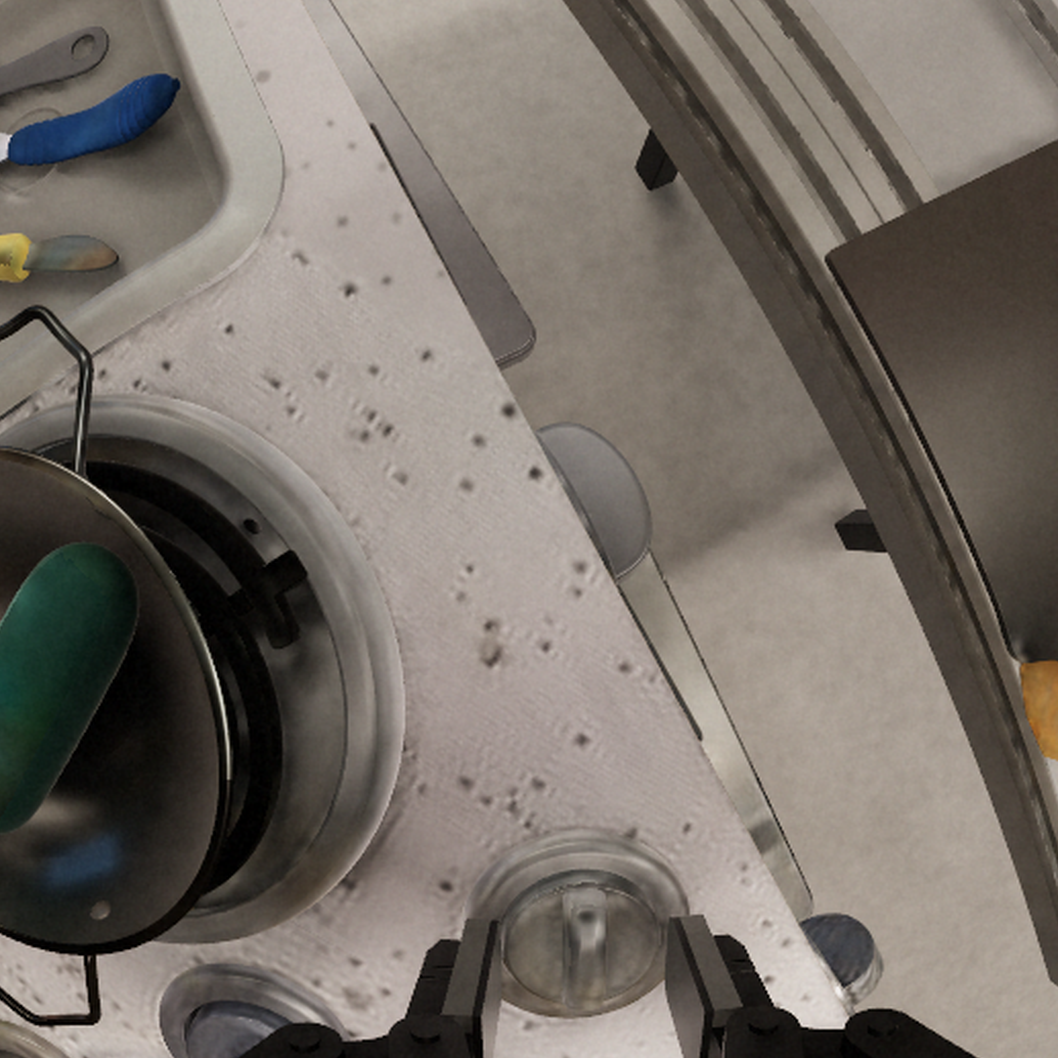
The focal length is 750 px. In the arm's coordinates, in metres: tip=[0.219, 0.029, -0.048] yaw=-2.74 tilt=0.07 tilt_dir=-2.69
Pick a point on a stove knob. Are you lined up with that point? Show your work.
Stove knob: at (596, 952)
Spot straight below the gripper: (582, 952)
Offset right in the image ≈ 0.003 m
Offset up in the image ≈ 0.000 m
Image right, in the arm's axes = (cos(yaw), sin(yaw)) = (cos(-2.74), sin(-2.74)) = (-0.920, -0.391)
Image up, in the arm's axes = (-sin(yaw), cos(yaw)) = (0.391, -0.920)
Move = offset right × image right + offset up × image up = 0.003 × (-0.920, -0.391) + 0.000 × (0.391, -0.920) = (-0.003, -0.001) m
New position = tip + move = (0.219, 0.029) + (-0.003, -0.001) = (0.216, 0.028) m
Distance to move = √((-0.003)² + (-0.001)²) = 0.003 m
Lined up (within 0.02 m)? 0.003 < 0.02, so yes
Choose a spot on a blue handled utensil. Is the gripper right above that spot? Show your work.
Blue handled utensil: at (68, 140)
Spot straight below the gripper: (582, 952)
Offset right in the image ≈ -0.180 m
Offset up in the image ≈ 0.228 m
Image right, in the arm's axes = (cos(yaw), sin(yaw)) = (cos(-2.74), sin(-2.74)) = (-0.920, -0.391)
Image up, in the arm's axes = (-sin(yaw), cos(yaw)) = (0.391, -0.920)
Move = offset right × image right + offset up × image up = -0.180 × (-0.920, -0.391) + 0.228 × (0.391, -0.920) = (0.255, -0.139) m
New position = tip + move = (0.219, 0.029) + (0.255, -0.139) = (0.474, -0.110) m
Distance to move = √(0.255² + (-0.139)²) = 0.290 m
Lined up (within 0.02 m)? 0.290 ≥ 0.02, so no
